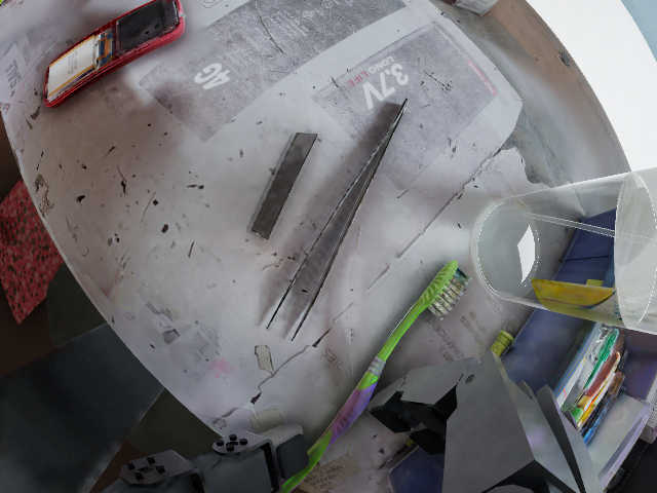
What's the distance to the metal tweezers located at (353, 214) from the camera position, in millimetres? 139
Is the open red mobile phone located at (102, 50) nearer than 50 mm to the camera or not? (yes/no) No.
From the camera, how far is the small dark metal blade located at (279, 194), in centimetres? 14
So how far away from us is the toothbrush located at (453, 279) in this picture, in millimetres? 145
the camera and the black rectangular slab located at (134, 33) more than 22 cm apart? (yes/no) No.
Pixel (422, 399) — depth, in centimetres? 10
